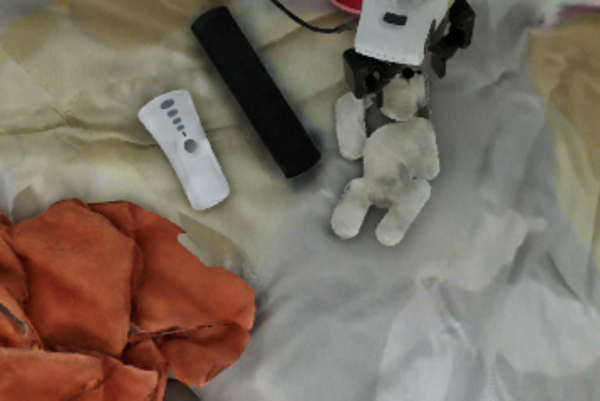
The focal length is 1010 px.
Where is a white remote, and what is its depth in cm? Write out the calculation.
Pixel: (176, 143)
Endpoints: (159, 95), (213, 204)
Span in pixels = √((213 − 159)² + (204 − 95)²) = 122 px
Actual span ≈ 13.3 cm
Depth = focal length × actual span / span in pixels = 1010 × 13.3 / 122 = 110.1 cm
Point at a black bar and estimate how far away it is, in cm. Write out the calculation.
Pixel: (222, 36)
Endpoints: (204, 11), (306, 171)
Span in pixels = √((306 − 204)² + (171 − 11)²) = 190 px
Actual span ≈ 21.4 cm
Depth = focal length × actual span / span in pixels = 1010 × 21.4 / 190 = 113.8 cm
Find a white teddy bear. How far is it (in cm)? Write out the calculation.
Pixel: (393, 143)
Endpoints: (342, 153), (437, 157)
Span in pixels = √((437 − 342)² + (157 − 153)²) = 95 px
Actual span ≈ 10.8 cm
Depth = focal length × actual span / span in pixels = 1010 × 10.8 / 95 = 114.8 cm
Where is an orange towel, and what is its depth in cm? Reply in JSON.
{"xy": [57, 400], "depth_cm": 102.4}
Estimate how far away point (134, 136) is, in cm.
112.6
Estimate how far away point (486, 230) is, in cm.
115.2
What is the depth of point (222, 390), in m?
1.168
